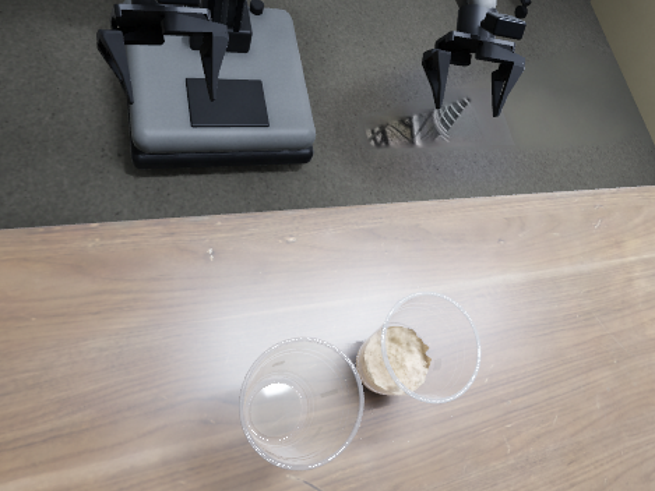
The clear plastic cup at [330, 405] or point [606, 268], which one's closer?
Answer:
The clear plastic cup at [330, 405]
what's the real distance point [566, 488] to the clear plastic cup at [330, 405]
Answer in inches.
Answer:
12.1 inches
Is point [91, 487] located more distant from the camera compared to point [249, 335]?
Answer:
No
Which sits closer to the camera, point [296, 184] or point [611, 301], in this frame?
Answer:
Point [611, 301]
Next: point [566, 488] or point [104, 129], which is closer to the camera?
Answer:
Point [566, 488]
For the log: distance between point [249, 335] and point [91, 487]? Answer in inches.
Answer:
6.8 inches
How far is point [104, 129] from point [296, 184]? Answer in inches.
Answer:
21.7 inches
For the log: distance between point [611, 301] and point [606, 268]? Answer in inches.
Answer:
1.9 inches
